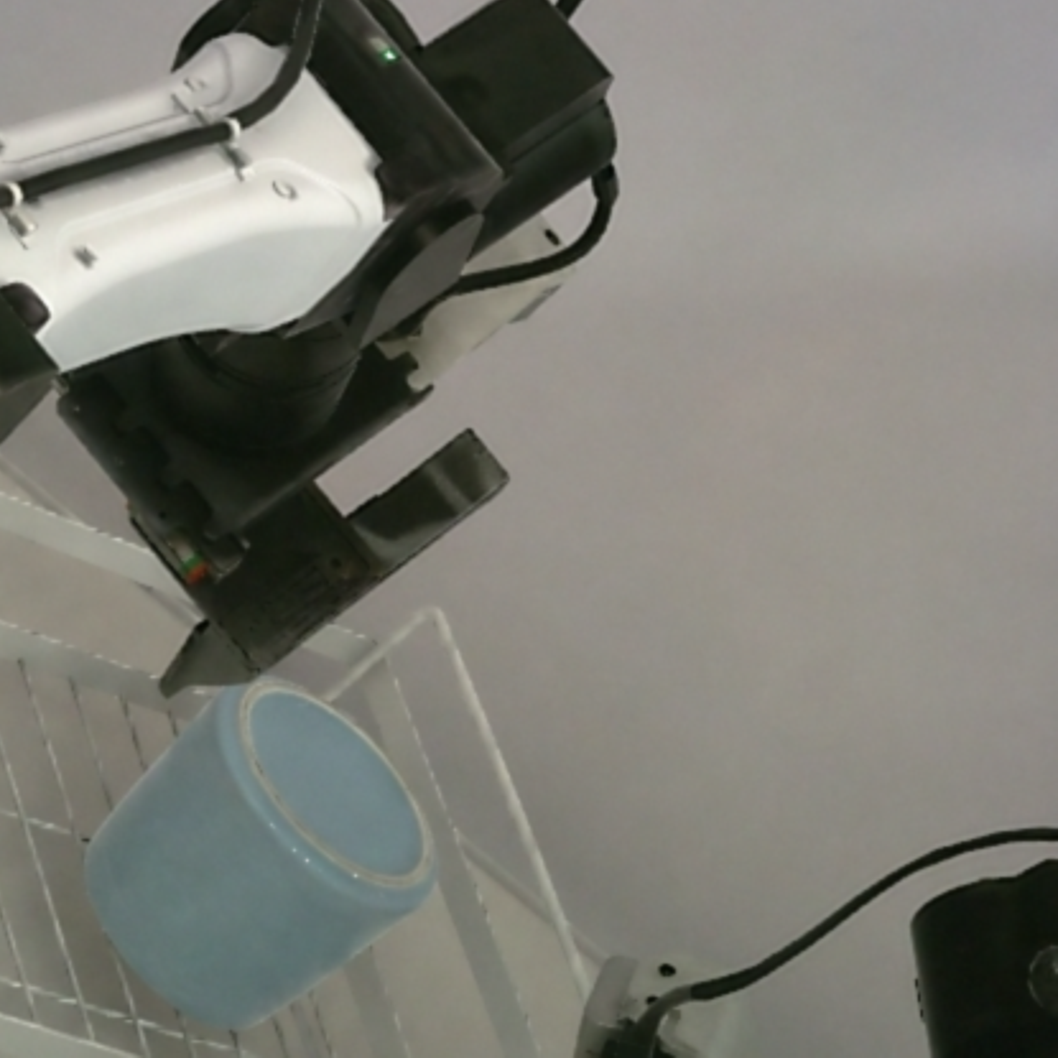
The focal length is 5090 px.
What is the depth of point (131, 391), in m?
1.454
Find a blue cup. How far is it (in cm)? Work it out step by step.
Position in the image: (240, 911)
Opposite edges: (140, 977), (375, 742)
Size in the image = sqrt((375 - 140)^2 + (977 - 742)^2) = 332 px
Physical size: about 12.4 cm
Distance = focal length * physical size / size in the image = 5090 * 12.4 / 332 = 190.1 cm
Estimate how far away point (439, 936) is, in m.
2.078
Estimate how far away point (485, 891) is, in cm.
213.1
